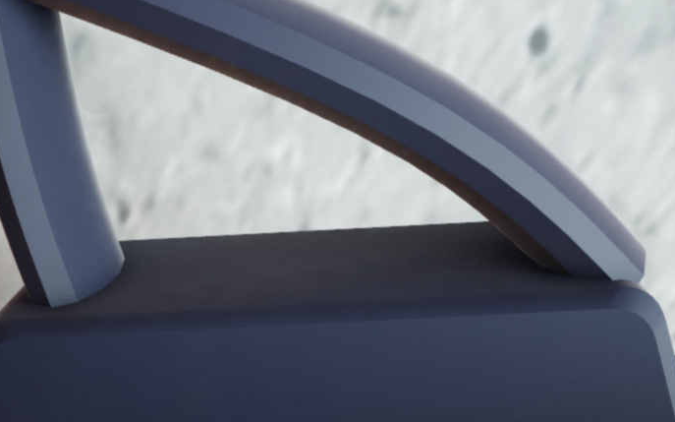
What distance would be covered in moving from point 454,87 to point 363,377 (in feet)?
0.10

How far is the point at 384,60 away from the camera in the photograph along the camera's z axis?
7.8 cm

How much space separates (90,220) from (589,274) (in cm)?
5.1

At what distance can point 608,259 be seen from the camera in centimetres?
8.1

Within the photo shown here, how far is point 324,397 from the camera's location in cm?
8.1

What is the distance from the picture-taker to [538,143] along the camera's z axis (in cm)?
8.4

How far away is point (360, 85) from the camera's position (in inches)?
2.98

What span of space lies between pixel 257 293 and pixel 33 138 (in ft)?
0.09

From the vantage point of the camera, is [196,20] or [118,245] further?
[118,245]

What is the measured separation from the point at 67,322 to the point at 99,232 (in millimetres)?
12

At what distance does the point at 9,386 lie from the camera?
8.0 cm

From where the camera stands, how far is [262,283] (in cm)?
8.5

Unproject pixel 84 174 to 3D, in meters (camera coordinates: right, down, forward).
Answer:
(-0.026, -0.004, 0.087)

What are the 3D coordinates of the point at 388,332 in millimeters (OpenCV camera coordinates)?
(5, 12, 79)

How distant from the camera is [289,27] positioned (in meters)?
0.07

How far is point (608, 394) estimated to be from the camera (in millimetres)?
81

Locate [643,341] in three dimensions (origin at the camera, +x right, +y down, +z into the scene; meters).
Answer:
(0.029, 0.012, 0.079)

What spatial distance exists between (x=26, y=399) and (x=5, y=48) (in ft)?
0.11
